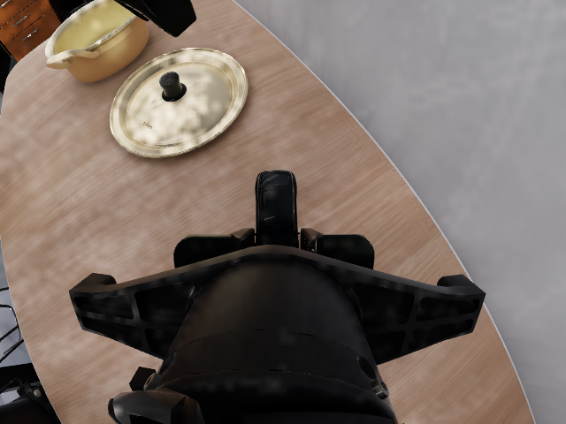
**Would you say the black rounded block at pixel (271, 229) or the gold pot lid at pixel (150, 107) is farther from the camera?**
The gold pot lid.

**how far away is the gold pot lid at pixel (150, 107) from the black rounded block at pixel (271, 229)**
20.9cm.

**From where the camera sits, does the surface at (364, 134) lie nearer than the surface at (330, 359)? Return a boolean.**
False

